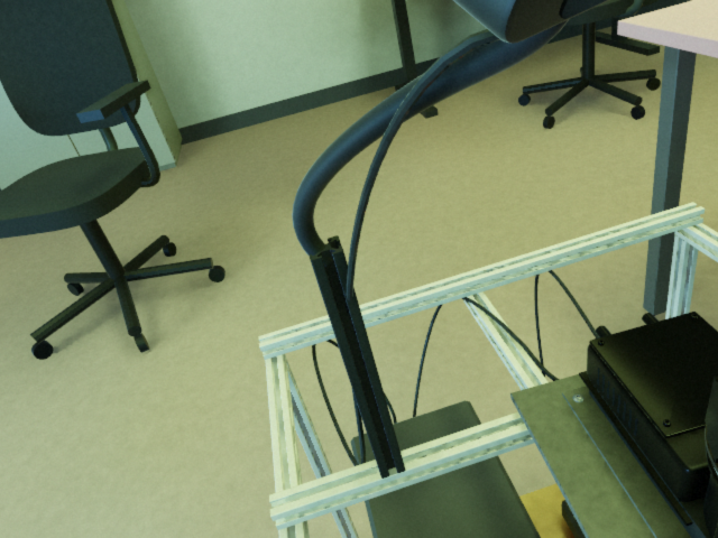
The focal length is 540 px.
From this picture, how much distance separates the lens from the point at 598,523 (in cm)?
34.8

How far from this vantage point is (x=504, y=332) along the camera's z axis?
1.849 feet

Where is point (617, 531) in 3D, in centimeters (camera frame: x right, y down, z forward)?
(16.6, 16.9, 34.1)

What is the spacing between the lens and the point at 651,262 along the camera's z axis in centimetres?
125.9

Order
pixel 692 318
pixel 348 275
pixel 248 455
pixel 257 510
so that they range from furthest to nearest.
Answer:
pixel 248 455
pixel 257 510
pixel 692 318
pixel 348 275

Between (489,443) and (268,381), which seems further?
(268,381)

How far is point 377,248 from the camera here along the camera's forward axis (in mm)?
1886

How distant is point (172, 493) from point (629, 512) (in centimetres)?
110.2

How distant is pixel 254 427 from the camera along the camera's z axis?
4.336 feet

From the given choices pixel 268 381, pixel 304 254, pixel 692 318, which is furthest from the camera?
pixel 304 254

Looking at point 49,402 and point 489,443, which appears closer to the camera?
point 489,443

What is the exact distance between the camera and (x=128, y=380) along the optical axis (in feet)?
5.204

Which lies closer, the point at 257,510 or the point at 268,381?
the point at 268,381

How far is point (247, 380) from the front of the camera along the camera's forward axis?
57.83 inches

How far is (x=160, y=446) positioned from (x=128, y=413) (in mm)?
192

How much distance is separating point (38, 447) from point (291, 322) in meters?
0.727

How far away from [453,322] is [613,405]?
1.091 metres

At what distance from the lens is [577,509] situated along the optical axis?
35.9 cm

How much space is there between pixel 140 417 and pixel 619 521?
134.5cm

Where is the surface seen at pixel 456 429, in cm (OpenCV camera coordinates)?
(11.8, 19.5, 65.0)

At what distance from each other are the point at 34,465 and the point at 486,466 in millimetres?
1268

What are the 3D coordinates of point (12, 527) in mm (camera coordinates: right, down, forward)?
(-775, 580, 1240)

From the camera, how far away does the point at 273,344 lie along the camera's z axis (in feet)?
1.963
